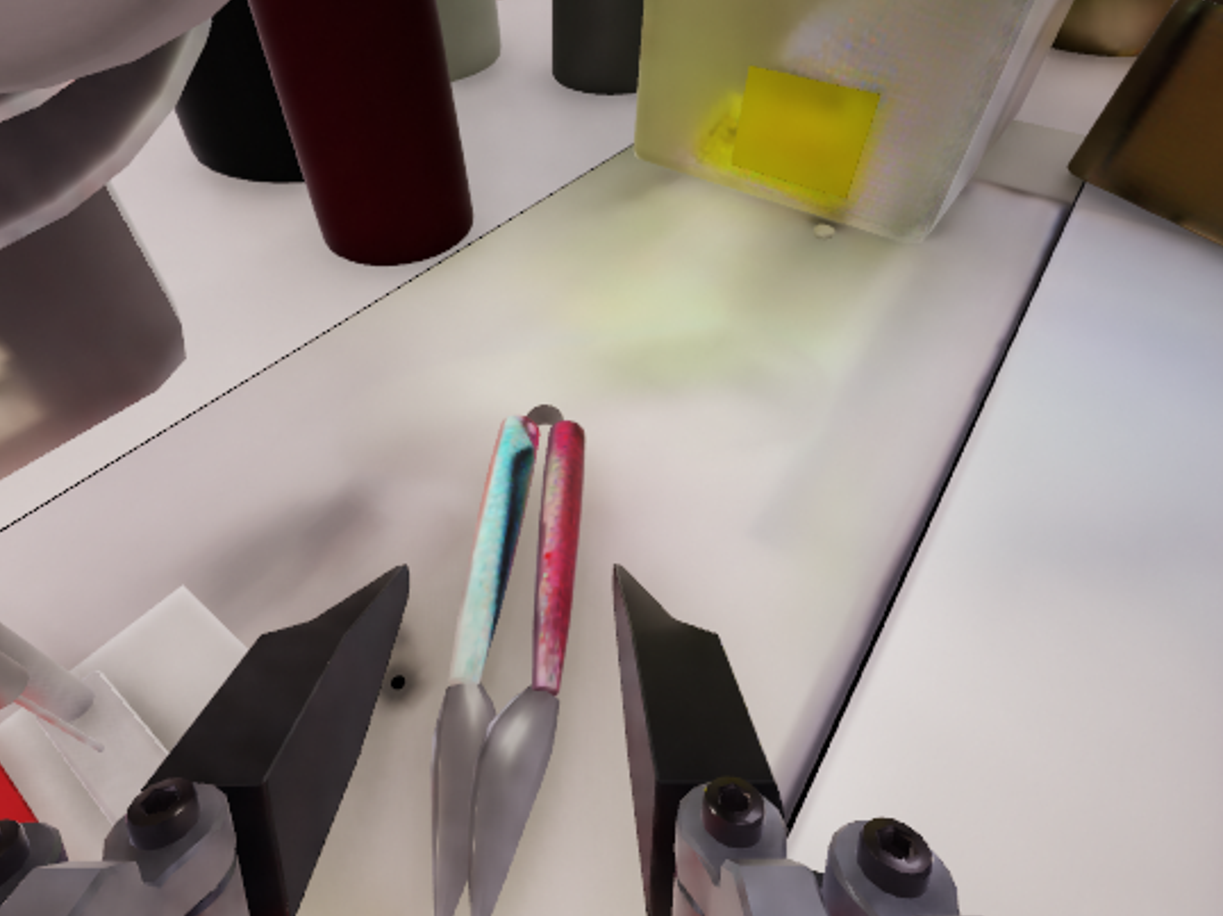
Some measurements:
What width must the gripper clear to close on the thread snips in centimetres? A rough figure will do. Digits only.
2

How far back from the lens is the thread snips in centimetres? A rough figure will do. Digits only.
10

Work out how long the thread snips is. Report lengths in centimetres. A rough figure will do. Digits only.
9

